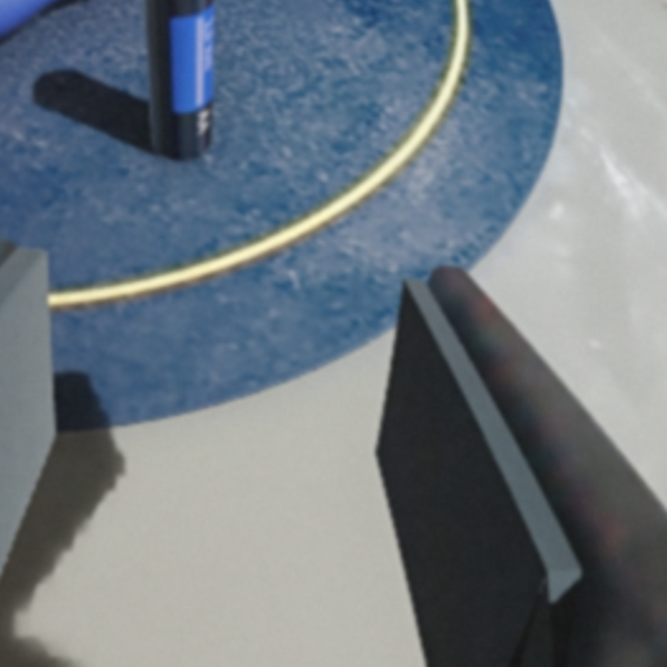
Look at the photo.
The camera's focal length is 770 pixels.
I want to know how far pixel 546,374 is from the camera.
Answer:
5.5 centimeters
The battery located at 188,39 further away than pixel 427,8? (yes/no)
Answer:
No
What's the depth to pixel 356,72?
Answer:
19.5 centimeters
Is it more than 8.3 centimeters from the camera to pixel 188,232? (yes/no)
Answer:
Yes
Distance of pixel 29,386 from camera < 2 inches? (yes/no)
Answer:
No
